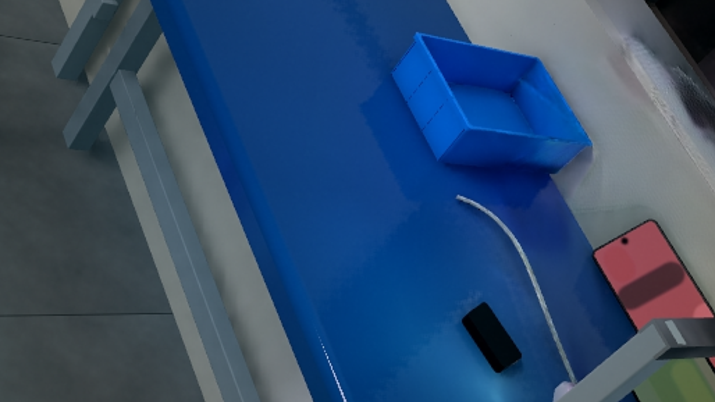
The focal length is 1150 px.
The red screen phone at pixel (648, 271) has a depth from the camera of 114 cm.
The distance from the blue tray at pixel (481, 121) to the point at (576, 226) is 15 cm.
The vector from the red screen phone at pixel (648, 271) to the point at (210, 401) has a length of 84 cm.
Of the blue tray at pixel (481, 121) and the point at (11, 150), the shallower in depth is the blue tray at pixel (481, 121).
The camera sees the point at (451, 181) at a depth of 112 cm.
From where the picture was taken, the point at (4, 305) is about 169 cm away.
The segment joining the point at (284, 157) and the point at (571, 231) has a length of 35 cm.
